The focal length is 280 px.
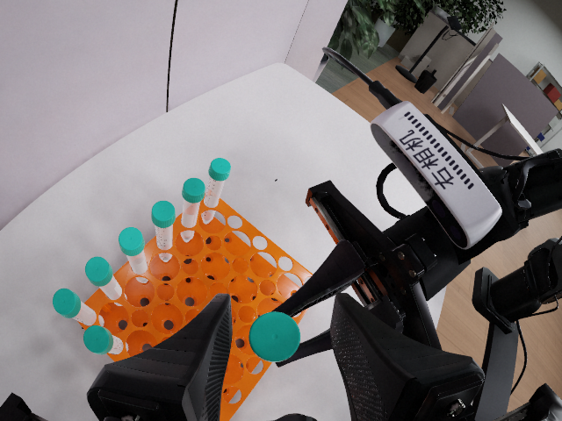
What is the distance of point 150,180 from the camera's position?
0.353 metres

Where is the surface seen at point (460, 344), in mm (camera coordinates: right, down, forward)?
(1097, 818, 1305)

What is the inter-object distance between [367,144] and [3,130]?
638 millimetres

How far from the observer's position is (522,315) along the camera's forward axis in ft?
1.177

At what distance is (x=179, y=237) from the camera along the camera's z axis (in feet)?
1.047

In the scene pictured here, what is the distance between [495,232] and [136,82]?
0.434 meters

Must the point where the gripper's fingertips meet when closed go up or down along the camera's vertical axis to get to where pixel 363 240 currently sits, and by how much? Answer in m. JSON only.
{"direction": "up", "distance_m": 0.024}

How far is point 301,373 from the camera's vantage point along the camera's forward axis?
29.1 centimetres

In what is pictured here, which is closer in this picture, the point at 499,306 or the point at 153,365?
the point at 153,365

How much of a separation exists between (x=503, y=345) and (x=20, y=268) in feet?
2.608

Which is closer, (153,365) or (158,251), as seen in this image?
(153,365)

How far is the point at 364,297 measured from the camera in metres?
0.184

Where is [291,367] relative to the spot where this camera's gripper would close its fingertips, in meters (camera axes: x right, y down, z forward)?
(0.011, 0.141, 0.175)

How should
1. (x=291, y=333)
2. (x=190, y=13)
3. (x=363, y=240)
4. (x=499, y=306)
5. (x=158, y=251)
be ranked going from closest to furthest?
(x=291, y=333) < (x=363, y=240) < (x=158, y=251) < (x=190, y=13) < (x=499, y=306)

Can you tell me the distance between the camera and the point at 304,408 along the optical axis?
0.268 meters

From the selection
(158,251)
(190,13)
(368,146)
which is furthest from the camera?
(368,146)

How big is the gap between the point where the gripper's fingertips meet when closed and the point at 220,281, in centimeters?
16.1

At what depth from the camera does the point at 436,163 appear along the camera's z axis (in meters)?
0.118

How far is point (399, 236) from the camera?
6.27 inches

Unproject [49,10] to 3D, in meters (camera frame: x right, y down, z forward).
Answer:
(-0.225, -0.195, 0.150)

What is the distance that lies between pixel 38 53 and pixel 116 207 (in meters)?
0.216

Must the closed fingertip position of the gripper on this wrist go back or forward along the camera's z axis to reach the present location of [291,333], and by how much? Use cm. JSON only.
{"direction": "back", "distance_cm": 1.8}

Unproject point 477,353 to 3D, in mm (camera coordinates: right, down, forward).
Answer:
(1274, 927, 1313)

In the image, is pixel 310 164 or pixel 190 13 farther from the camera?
pixel 310 164

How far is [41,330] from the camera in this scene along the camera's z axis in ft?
0.673

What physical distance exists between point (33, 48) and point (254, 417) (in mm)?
457

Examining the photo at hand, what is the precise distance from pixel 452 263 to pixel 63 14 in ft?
1.324
